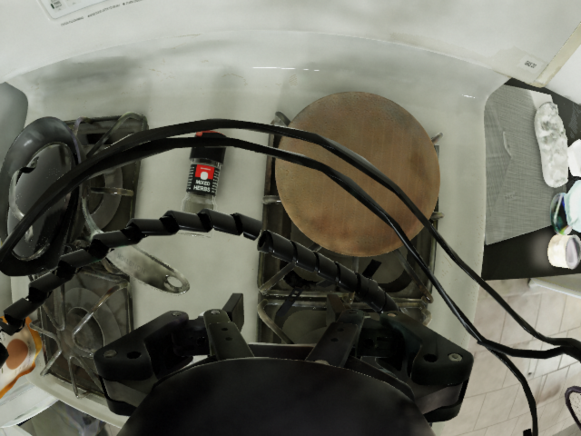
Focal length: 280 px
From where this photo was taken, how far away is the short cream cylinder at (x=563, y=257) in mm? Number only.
428
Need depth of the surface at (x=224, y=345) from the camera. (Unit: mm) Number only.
90
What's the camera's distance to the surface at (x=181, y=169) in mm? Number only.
334
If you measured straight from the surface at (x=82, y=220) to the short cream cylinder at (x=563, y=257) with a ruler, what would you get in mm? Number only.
877
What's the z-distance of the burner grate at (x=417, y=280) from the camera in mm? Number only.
288
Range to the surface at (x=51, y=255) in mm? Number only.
248
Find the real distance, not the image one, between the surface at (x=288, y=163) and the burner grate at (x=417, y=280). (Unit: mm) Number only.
188
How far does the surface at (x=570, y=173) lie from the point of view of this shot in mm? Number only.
485
